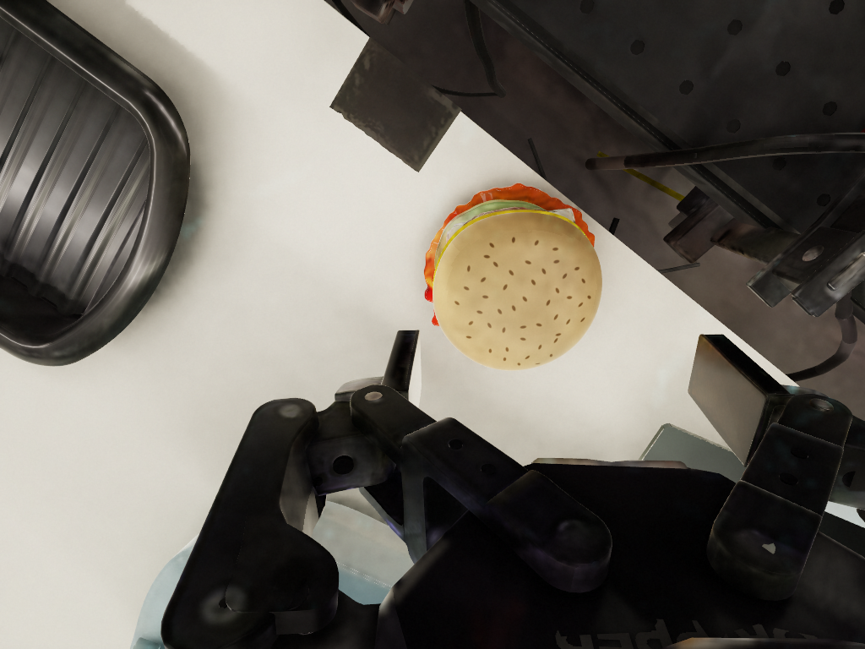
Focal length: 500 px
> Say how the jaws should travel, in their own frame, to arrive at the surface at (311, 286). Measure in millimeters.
106 to the left; 12 down; 84 forward
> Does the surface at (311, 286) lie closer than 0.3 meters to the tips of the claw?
yes
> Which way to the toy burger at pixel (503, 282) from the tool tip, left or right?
left
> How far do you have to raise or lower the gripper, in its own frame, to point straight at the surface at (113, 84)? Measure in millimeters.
82 up
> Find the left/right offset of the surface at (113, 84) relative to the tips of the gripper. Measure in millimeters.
172 to the left
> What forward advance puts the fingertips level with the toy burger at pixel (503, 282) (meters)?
0.023
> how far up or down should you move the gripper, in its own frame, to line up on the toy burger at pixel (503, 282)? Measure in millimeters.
13 up
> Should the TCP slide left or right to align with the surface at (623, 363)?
right
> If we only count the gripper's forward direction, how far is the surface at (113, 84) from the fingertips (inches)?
2.5
